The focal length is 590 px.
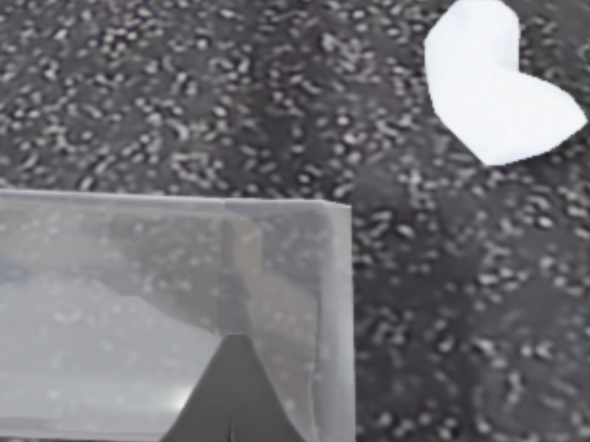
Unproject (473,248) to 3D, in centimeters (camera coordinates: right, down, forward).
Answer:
(5.1, 0.8, 17.2)

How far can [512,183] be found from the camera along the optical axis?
18.1 cm

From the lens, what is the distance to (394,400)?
153 mm

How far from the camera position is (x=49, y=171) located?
0.560 feet

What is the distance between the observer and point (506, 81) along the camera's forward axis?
0.588ft

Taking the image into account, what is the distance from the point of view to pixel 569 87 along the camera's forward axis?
0.20 m

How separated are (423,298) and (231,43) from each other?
103 millimetres

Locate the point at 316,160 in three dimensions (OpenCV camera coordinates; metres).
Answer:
(0.006, -0.018, 0.179)

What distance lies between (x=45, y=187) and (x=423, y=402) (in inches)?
4.82

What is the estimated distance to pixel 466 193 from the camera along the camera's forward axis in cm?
17.9

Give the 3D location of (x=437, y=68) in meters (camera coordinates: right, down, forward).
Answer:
(0.044, -0.048, 0.190)

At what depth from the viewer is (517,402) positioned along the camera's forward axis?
155mm

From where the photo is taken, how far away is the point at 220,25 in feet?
0.65

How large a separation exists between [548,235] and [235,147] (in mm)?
96

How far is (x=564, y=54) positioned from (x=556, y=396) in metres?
0.11

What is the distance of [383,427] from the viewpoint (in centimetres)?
15.0
